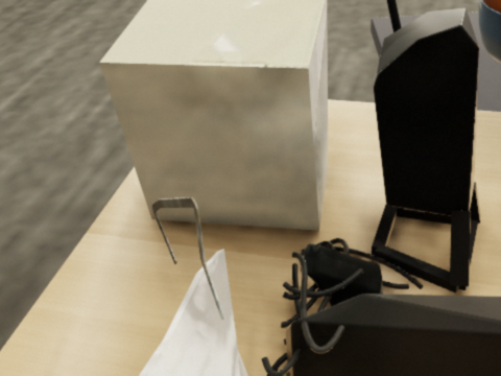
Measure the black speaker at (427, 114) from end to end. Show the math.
Physical size ≈ 17.6 cm
Opposite edges: (425, 280), (429, 11)
Size in pixels = √((429 - 425)² + (280 - 11)²) = 269 px
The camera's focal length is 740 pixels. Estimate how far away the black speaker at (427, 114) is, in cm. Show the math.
Depth = focal length · physical size / size in pixels = 740 · 17.6 / 269 = 48.4 cm
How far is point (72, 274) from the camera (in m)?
0.525
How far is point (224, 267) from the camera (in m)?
0.412
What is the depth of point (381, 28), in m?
1.366
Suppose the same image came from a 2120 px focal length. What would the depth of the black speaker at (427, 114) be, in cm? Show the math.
Depth = focal length · physical size / size in pixels = 2120 · 17.6 / 269 = 138.7 cm
